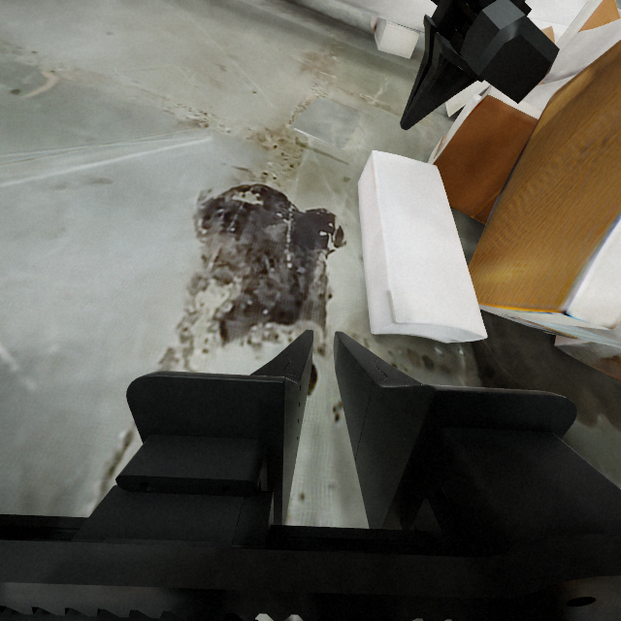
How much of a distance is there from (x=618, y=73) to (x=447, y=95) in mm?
119

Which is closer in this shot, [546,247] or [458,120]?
[546,247]

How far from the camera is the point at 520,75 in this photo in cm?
14.7

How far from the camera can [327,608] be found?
23mm

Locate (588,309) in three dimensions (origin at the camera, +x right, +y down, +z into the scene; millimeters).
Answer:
(175, -1, 123)

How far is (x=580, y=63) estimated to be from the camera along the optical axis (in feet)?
0.740

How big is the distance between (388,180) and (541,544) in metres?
0.275

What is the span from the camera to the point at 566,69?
0.780ft

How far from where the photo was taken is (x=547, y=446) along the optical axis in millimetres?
36

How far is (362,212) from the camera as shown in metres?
0.254

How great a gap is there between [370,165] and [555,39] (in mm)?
645

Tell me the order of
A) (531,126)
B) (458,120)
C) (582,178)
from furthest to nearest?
(458,120) > (531,126) > (582,178)

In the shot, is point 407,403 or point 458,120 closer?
point 407,403

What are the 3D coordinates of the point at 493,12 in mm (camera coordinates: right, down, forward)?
(128, -209, 137)

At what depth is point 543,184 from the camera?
170 mm

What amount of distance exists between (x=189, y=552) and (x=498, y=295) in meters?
0.250

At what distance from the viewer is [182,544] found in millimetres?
29
